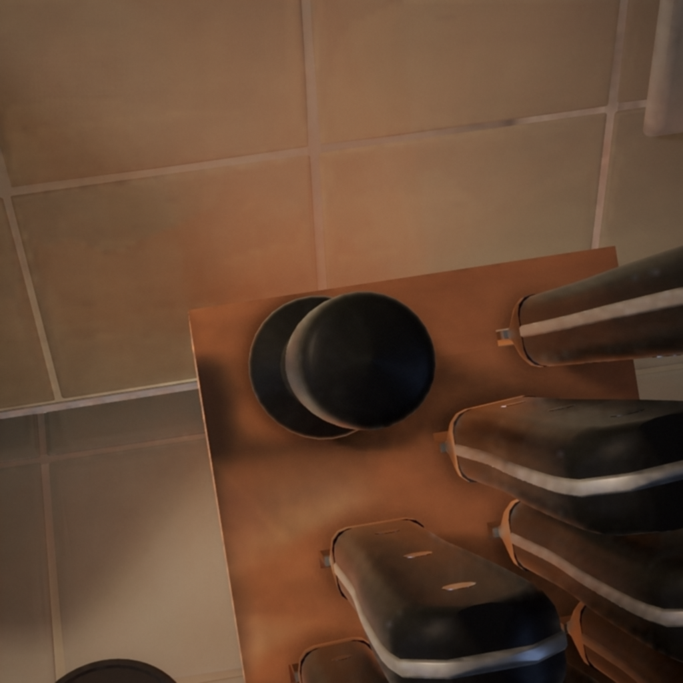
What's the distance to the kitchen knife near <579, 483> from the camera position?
21.9 centimeters.
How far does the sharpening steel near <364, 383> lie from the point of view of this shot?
23.9 centimeters.
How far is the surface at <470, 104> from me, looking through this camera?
54.7 centimeters.
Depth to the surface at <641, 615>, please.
22.6 centimeters.
